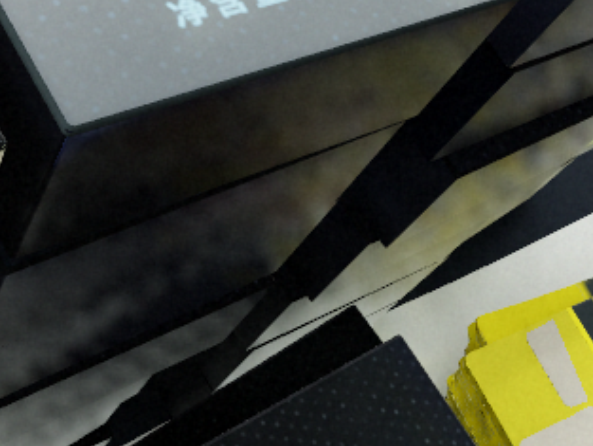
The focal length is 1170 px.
Input: the camera and pixel (x=116, y=158) more than 10 cm apart? (yes/no)
Output: Yes
Input: Identify whichever of pixel (x=42, y=186) and pixel (x=389, y=175) lies farther from the camera.
Output: pixel (x=389, y=175)
Input: Pick the nearer of the stacked box at (x=523, y=93) and pixel (x=101, y=156).
Output: pixel (x=101, y=156)
Input: Give me the range from the camera to pixel (x=571, y=55). [cm]
Output: 37.8
Input: Compare the depth of pixel (x=340, y=321) and pixel (x=25, y=247); which is closer to the camera?
Output: pixel (x=25, y=247)
Input: Find the distance between pixel (x=340, y=321) and the stacked box at (x=523, y=93). [cm]
Output: 13.9
Input: how far between pixel (x=116, y=158) and pixel (x=25, y=247)
[cm]
Output: 3.4
